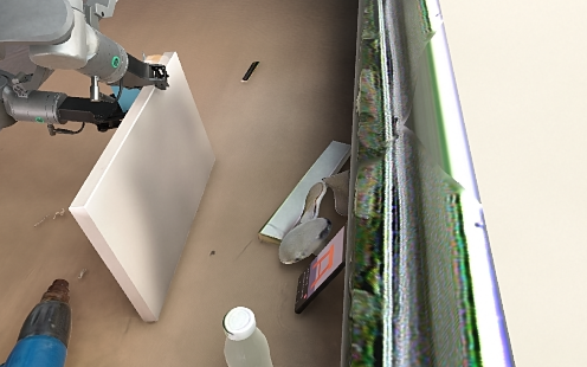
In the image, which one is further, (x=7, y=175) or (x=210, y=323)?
(x=7, y=175)

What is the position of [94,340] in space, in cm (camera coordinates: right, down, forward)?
(-29.2, 23.2, 79.8)

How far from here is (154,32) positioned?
1595 millimetres

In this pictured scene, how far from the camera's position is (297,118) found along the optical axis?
1195mm

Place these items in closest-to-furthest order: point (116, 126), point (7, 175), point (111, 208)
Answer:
1. point (111, 208)
2. point (116, 126)
3. point (7, 175)

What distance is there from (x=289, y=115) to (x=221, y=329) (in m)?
0.570

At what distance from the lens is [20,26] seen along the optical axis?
562 mm

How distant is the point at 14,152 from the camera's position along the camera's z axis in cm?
118.5

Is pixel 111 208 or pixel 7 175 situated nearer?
pixel 111 208

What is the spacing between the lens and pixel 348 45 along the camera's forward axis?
4.746 feet

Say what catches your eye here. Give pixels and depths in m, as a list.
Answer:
- blue heat gun [46,351]: 0.723 m
- black phone [311,282]: 0.774 m

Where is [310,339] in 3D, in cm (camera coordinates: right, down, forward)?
(2.5, 22.7, 75.9)

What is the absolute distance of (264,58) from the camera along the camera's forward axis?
1424mm

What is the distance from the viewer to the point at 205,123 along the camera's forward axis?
1.210m

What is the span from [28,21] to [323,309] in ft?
1.728

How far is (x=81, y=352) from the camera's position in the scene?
785 mm

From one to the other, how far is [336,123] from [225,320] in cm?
65.1

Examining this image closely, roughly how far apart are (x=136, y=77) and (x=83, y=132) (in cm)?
50.4
